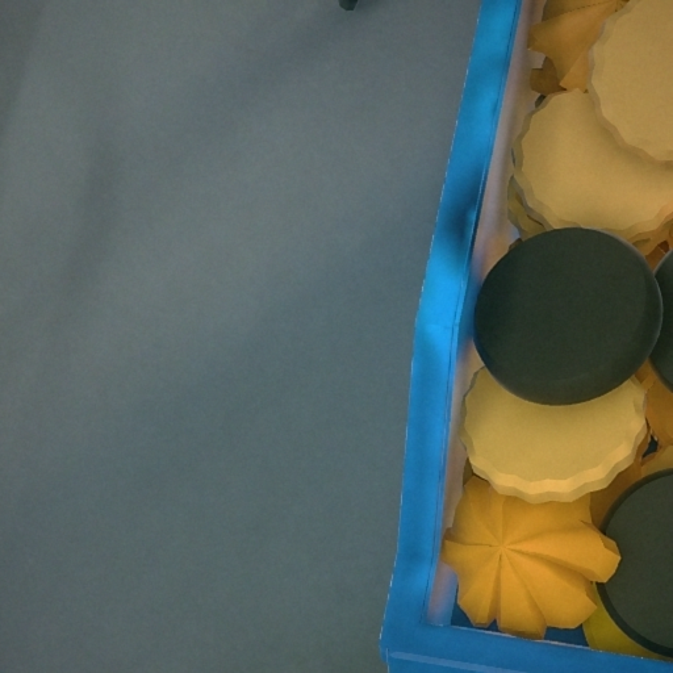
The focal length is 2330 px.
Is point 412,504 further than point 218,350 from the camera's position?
No

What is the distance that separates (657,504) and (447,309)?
0.238ft

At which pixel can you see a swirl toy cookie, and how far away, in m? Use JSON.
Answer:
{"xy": [502, 543], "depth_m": 0.551}

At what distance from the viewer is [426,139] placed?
70.3 cm

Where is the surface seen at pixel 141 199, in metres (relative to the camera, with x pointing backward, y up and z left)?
(-0.699, 0.041, 0.059)

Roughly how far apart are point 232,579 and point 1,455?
0.254 feet

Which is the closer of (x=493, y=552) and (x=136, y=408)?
(x=493, y=552)

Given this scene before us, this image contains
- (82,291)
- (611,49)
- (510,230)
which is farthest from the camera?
(82,291)

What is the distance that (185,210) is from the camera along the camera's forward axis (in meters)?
0.70

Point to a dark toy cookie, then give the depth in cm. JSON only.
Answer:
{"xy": [567, 337], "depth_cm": 55.1}

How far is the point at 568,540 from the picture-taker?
1.802ft

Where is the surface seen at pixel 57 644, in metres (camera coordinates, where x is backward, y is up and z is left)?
(-0.631, -0.084, 0.076)

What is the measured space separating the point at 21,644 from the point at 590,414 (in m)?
0.18

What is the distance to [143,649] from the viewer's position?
629mm

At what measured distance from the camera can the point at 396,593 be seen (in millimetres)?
557

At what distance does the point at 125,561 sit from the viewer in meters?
0.64

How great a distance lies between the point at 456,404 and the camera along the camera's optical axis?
55.5cm

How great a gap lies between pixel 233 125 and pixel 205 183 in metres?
0.02

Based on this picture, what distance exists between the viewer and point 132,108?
2.348ft
